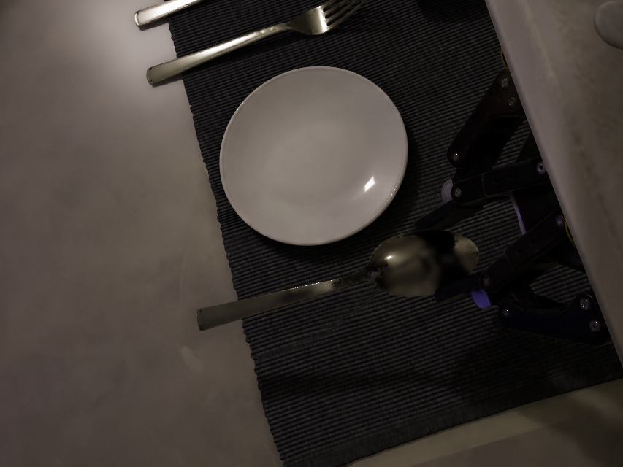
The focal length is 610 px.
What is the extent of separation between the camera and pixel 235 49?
0.49m

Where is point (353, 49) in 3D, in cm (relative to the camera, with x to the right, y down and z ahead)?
(3.3, -14.4, 47.7)

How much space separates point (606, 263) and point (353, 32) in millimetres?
360

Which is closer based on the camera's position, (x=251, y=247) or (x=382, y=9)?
(x=251, y=247)

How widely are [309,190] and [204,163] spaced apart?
90mm

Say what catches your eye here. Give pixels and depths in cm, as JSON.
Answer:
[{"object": "white plate", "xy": [341, 168], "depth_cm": 44.8}, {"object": "spoon", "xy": [422, 257], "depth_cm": 34.7}, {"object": "silver fork", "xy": [313, 22], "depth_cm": 48.6}]

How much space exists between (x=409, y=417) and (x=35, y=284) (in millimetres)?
302

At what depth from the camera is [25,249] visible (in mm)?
486

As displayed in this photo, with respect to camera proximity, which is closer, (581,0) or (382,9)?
(581,0)

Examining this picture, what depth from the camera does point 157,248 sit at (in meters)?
0.47

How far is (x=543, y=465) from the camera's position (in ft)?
1.25

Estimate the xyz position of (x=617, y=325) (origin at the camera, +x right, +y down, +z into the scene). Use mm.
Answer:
(83, 25, 165)

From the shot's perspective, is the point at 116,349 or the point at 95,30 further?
the point at 95,30

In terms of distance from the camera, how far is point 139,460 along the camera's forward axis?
0.43 meters

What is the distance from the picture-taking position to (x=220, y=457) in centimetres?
41.8

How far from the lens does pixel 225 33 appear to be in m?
0.50

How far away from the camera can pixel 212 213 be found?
0.47 m

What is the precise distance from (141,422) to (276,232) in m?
0.17
